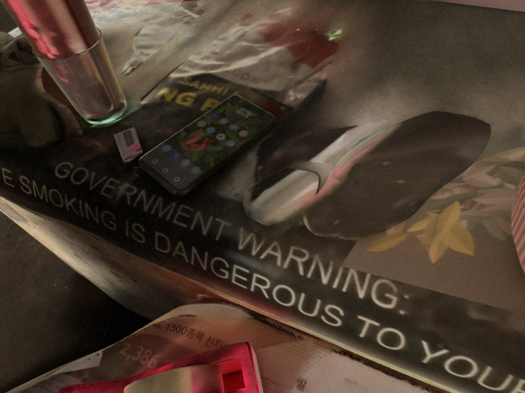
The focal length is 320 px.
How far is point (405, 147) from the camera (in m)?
0.322
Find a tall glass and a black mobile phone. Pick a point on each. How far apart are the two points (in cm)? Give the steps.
Tall glass: at (95, 88), depth ≈ 37.1 cm
Black mobile phone: at (227, 132), depth ≈ 38.1 cm
Difference in the image plane ≈ 15.8 cm
Depth difference = 38.1 − 37.1 = 1.0 cm
Total distance = √(difference in the image plane² + depth difference²) = √(15.8² + 1.0²) = 15.8 cm
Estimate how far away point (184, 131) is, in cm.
38.6
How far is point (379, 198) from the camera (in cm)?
31.1
